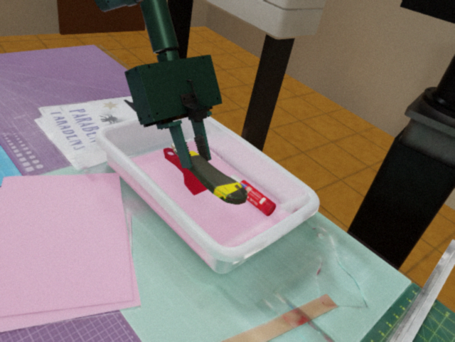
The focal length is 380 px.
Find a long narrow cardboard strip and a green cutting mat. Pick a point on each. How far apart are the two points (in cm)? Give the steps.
Long narrow cardboard strip: at (269, 330), depth ≈ 56.4 cm
Green cutting mat: at (392, 325), depth ≈ 61.5 cm
Gap across the image ≈ 20.4 cm
Depth gap = 61.5 - 56.4 = 5.1 cm
Distance = sqrt(gap across the image^2 + depth gap^2) = sqrt(20.4^2 + 5.1^2) = 21.0 cm
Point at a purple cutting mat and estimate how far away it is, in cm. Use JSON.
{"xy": [81, 64], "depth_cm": 117.9}
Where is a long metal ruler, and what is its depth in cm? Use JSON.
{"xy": [429, 296], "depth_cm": 67.4}
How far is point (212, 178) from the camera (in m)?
0.63
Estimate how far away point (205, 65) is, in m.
0.66
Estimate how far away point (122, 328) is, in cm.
53.0
